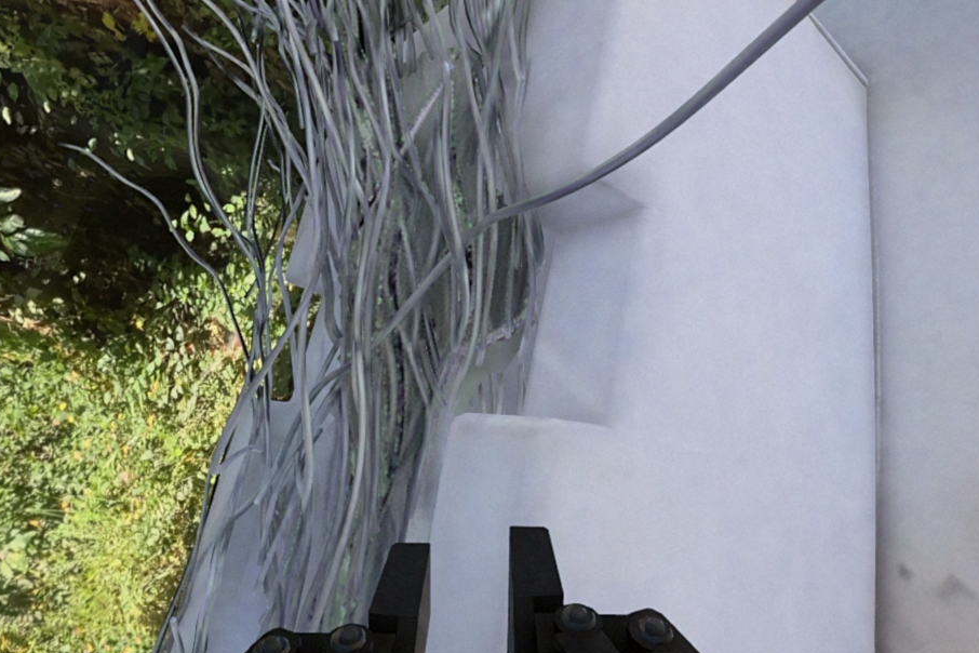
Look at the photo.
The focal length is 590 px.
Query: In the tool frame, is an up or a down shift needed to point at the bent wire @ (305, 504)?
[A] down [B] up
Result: [A] down
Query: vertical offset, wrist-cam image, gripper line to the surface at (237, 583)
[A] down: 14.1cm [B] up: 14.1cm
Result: [A] down: 14.1cm
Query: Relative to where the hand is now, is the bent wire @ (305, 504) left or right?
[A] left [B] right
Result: [A] left
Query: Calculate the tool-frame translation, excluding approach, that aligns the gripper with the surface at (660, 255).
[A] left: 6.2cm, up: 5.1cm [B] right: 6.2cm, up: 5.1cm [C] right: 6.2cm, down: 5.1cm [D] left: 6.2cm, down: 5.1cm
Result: [B] right: 6.2cm, up: 5.1cm
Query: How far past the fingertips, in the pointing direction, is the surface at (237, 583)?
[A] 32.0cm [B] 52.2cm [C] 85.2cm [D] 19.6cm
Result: [D] 19.6cm
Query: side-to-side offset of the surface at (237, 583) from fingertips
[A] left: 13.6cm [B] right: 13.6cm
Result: [A] left: 13.6cm
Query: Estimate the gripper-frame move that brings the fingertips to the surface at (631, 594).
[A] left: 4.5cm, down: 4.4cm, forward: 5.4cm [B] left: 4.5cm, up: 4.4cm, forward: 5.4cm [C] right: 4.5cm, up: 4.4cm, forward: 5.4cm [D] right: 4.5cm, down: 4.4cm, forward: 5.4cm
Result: [D] right: 4.5cm, down: 4.4cm, forward: 5.4cm
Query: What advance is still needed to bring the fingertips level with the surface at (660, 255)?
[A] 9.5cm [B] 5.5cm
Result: [A] 9.5cm
